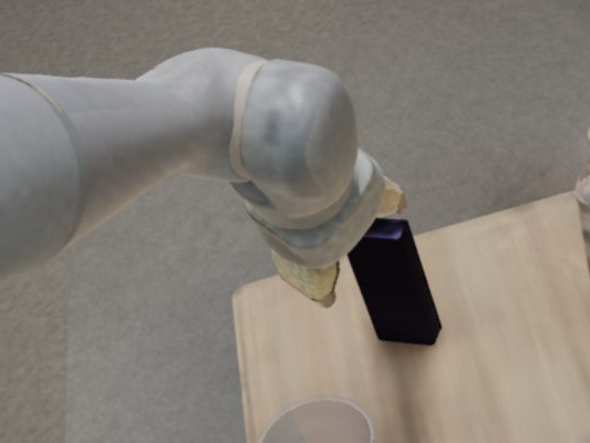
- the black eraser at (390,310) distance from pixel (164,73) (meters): 0.48
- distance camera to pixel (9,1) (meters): 2.92
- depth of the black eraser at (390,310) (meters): 1.21
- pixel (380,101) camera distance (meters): 2.28
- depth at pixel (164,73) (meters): 0.79
